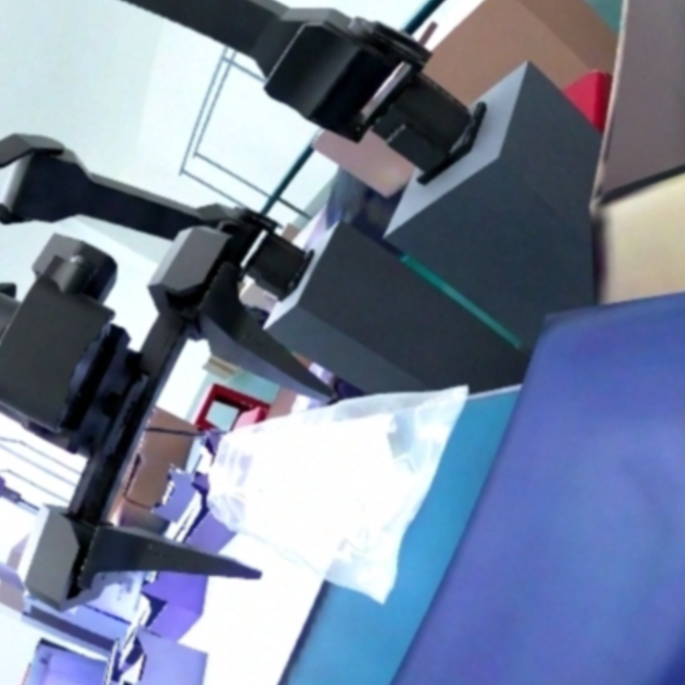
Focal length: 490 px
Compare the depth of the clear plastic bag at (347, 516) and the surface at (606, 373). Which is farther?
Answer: clear plastic bag at (347, 516)
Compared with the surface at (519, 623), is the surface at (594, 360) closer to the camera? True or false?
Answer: false
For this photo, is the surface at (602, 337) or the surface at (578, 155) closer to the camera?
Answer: surface at (602, 337)
